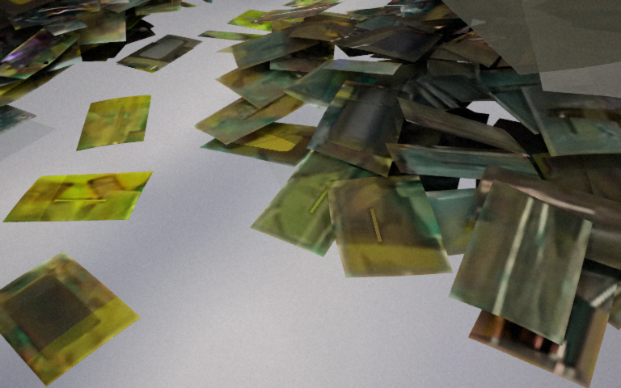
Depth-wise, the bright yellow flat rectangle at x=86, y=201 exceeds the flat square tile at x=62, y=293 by 3.2 centimeters.
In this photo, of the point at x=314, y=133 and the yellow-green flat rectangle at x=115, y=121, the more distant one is the yellow-green flat rectangle at x=115, y=121.
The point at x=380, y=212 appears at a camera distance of 14.6 centimeters.
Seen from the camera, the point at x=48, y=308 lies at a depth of 13.7 centimeters.
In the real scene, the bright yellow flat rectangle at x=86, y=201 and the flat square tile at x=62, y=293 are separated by 4.1 centimeters, point to point.
